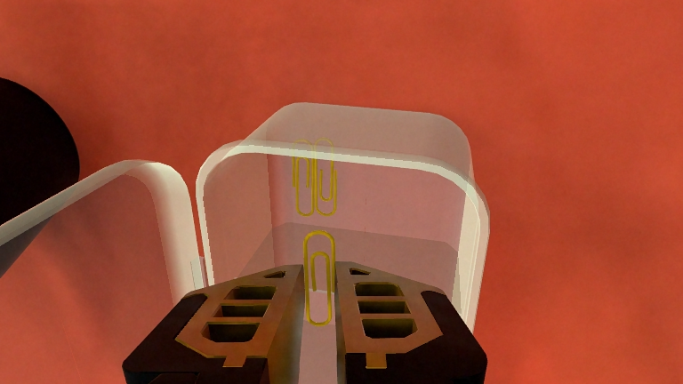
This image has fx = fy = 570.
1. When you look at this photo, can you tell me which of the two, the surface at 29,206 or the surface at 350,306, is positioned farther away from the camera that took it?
surface at 29,206
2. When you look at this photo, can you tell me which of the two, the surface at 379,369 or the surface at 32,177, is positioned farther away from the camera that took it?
surface at 32,177
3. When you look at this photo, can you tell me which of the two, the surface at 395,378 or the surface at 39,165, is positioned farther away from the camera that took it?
surface at 39,165
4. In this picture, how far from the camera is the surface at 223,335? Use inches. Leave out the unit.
4.7
